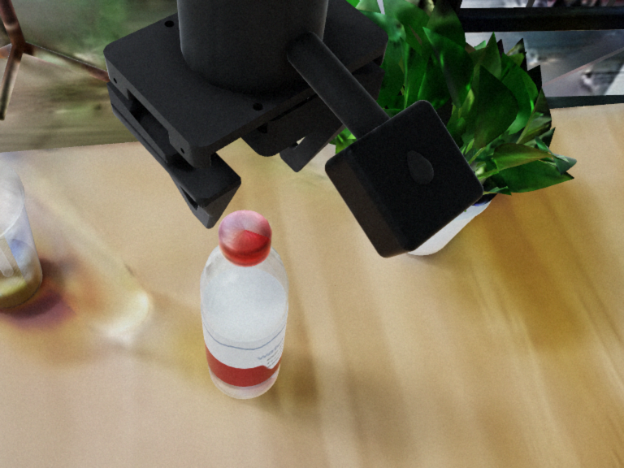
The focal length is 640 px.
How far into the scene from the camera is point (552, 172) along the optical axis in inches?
20.43

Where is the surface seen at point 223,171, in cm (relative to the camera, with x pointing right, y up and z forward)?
(-3.6, 2.5, 26.1)

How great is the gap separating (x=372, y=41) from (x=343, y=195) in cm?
8.0

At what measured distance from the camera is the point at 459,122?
47.9cm

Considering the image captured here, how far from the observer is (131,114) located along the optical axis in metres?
0.260

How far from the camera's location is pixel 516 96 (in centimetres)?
55.6

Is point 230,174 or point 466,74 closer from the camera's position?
point 230,174

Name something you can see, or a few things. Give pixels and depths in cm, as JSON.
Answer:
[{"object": "water bottle", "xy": [254, 320], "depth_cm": 42.5}]

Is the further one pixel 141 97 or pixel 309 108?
pixel 309 108

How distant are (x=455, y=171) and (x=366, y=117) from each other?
0.121ft

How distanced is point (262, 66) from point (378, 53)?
60 millimetres

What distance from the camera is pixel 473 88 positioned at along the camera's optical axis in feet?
1.601

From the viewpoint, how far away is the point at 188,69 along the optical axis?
0.250m

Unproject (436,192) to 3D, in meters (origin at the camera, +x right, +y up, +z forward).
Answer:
(0.043, 0.014, 0.221)

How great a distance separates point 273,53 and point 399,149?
5.8 centimetres

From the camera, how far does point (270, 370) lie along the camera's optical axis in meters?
0.511

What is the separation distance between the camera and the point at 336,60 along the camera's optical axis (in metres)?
0.229

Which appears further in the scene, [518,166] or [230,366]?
[518,166]
